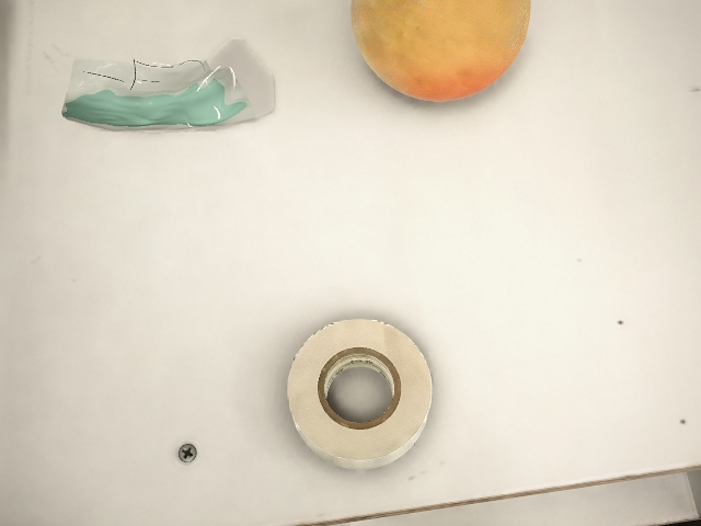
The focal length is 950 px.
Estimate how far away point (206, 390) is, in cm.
37.6
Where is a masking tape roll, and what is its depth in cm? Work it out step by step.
Location: (366, 346)
Edge pixels: (359, 319), (359, 470)
Size in the image = 470 − 319 = 151 px
Real size ≈ 5.6 cm
Depth = focal length × real size ÷ size in the image = 950 × 5.6 ÷ 151 = 35.2 cm
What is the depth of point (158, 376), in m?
0.38
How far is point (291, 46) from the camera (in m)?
0.43
